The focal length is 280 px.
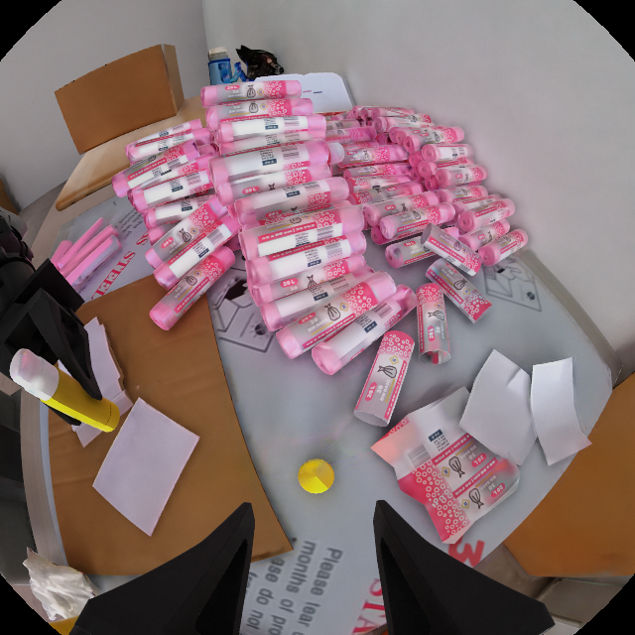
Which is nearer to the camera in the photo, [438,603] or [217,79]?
[438,603]

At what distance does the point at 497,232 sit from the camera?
34.0 centimetres

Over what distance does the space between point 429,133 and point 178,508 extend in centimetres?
56.0

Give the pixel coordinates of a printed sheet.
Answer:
(472, 472)

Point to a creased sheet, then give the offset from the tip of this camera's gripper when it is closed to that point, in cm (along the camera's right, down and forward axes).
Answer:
(509, 397), offset (18.9, 0.0, 13.0)

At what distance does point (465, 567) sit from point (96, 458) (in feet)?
0.984

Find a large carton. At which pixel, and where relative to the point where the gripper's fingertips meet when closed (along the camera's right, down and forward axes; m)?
(147, 98), offset (-0.521, -0.749, 0.472)

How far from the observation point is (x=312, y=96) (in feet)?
1.752

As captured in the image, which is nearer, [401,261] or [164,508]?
[164,508]

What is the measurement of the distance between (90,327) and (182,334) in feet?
0.464

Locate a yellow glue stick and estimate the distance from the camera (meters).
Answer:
(89,413), 0.136 meters

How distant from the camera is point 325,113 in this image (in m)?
0.558

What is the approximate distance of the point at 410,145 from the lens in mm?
357

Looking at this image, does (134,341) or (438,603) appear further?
(134,341)

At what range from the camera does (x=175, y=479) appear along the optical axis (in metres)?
0.187

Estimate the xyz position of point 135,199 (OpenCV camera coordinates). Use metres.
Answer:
(-0.218, -0.141, 0.268)

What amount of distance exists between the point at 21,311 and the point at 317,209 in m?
0.282

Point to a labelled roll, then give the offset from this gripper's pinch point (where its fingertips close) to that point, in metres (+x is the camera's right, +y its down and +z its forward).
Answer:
[360, 330], offset (0.040, -0.065, 0.155)

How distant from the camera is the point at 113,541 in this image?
14.6cm

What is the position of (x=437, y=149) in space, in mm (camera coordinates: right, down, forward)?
(175, -245, 334)

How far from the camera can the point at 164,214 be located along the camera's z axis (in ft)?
0.971

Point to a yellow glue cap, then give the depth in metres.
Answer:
(310,474), 0.177 metres

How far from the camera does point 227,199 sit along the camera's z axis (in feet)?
0.815
